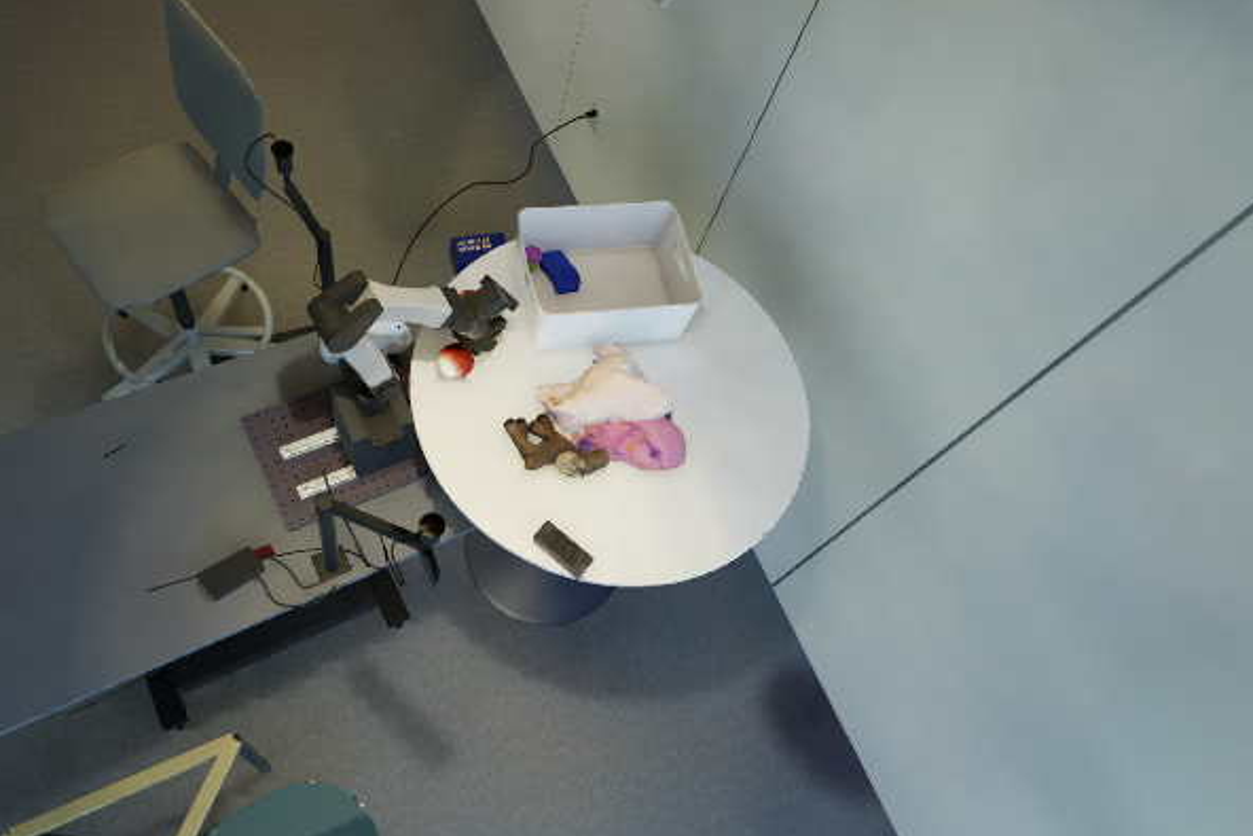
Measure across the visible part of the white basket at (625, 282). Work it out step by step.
Real size ~ 40.2 cm
Opposite edges: (518, 280), (693, 264)
Apparent size = sqrt((693 - 518)**2 + (280 - 264)**2) = 176 px
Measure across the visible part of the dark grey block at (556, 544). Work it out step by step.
Real size ~ 12.4 cm
Opposite edges: (539, 529), (585, 569)
Apparent size = sqrt((585 - 539)**2 + (569 - 529)**2) = 61 px
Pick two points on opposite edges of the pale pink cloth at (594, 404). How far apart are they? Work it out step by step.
Real size ~ 22.4 cm
Opposite edges: (560, 427), (643, 372)
Apparent size = sqrt((643 - 560)**2 + (427 - 372)**2) = 100 px
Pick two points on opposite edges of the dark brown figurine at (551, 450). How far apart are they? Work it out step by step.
Real size ~ 21.2 cm
Opposite edges: (504, 422), (589, 473)
Apparent size = sqrt((589 - 504)**2 + (473 - 422)**2) = 99 px
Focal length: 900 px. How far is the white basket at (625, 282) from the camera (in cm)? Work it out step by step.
Depth = focal length * real size / apparent size = 900 * 40.2 / 176 = 205.6 cm
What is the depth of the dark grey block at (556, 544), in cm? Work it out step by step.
Depth = focal length * real size / apparent size = 900 * 12.4 / 61 = 183.0 cm
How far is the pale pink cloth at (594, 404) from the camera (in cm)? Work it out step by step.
Depth = focal length * real size / apparent size = 900 * 22.4 / 100 = 201.6 cm
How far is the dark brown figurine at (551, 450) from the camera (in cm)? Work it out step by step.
Depth = focal length * real size / apparent size = 900 * 21.2 / 99 = 192.7 cm
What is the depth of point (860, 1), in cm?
196.7
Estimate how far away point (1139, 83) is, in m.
1.461
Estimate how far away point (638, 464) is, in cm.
195.0
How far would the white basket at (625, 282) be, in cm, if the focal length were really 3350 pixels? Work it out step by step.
Depth = focal length * real size / apparent size = 3350 * 40.2 / 176 = 765.2 cm
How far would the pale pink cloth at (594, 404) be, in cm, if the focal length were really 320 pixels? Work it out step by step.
Depth = focal length * real size / apparent size = 320 * 22.4 / 100 = 71.7 cm
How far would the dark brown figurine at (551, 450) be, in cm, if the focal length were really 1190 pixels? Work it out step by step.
Depth = focal length * real size / apparent size = 1190 * 21.2 / 99 = 254.8 cm
